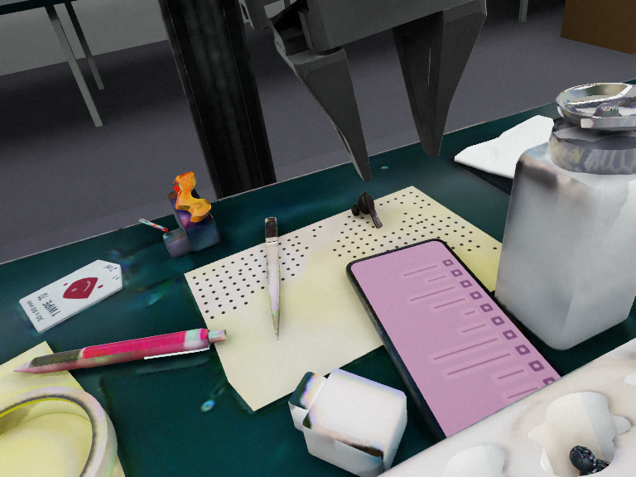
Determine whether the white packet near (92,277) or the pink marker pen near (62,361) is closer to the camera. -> The pink marker pen is in front.
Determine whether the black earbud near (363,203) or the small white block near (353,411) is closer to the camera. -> The small white block is in front.
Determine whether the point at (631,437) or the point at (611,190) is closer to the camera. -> The point at (631,437) is in front.
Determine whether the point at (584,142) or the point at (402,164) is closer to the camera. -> The point at (584,142) is in front.
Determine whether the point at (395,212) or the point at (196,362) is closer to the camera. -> The point at (196,362) is in front.
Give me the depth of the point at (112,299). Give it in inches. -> Estimated at 14.1 in.
